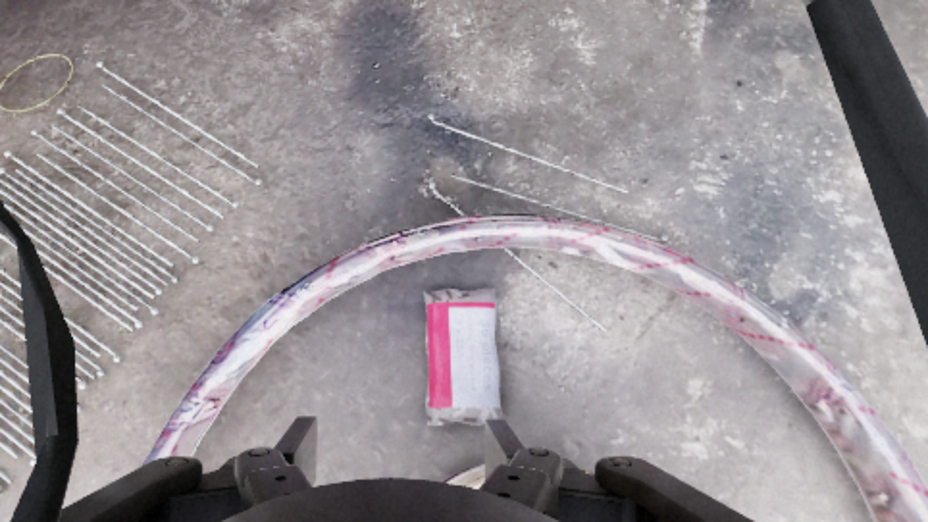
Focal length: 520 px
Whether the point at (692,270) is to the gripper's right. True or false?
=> true
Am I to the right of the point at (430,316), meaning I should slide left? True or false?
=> false
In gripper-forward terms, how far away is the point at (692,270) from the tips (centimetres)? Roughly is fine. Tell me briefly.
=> That'd be 14 cm.
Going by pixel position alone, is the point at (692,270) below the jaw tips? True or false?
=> False.
